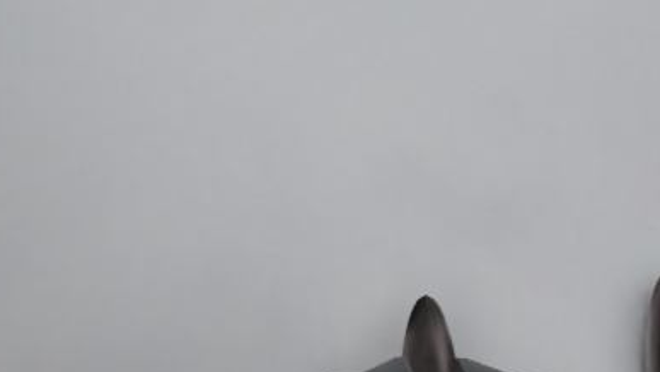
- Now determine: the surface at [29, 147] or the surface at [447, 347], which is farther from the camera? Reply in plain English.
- Measured from the camera, the farther of the surface at [29, 147] and the surface at [447, 347] is the surface at [29, 147].
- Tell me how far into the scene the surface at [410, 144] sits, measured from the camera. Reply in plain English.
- The surface at [410, 144] appears at a camera distance of 27.1 centimetres.
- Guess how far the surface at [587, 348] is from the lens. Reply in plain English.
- The estimated depth of the surface at [587, 348] from the camera is 26.0 centimetres.
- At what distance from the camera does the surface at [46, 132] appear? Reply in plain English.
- The range from the camera to the surface at [46, 132] is 27.4 centimetres.
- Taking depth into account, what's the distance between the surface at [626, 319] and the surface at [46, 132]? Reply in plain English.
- distance from the surface at [626, 319] to the surface at [46, 132] is roughly 11.3 centimetres
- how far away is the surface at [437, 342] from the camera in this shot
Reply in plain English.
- From the lens, the surface at [437, 342] is about 22.8 centimetres away.
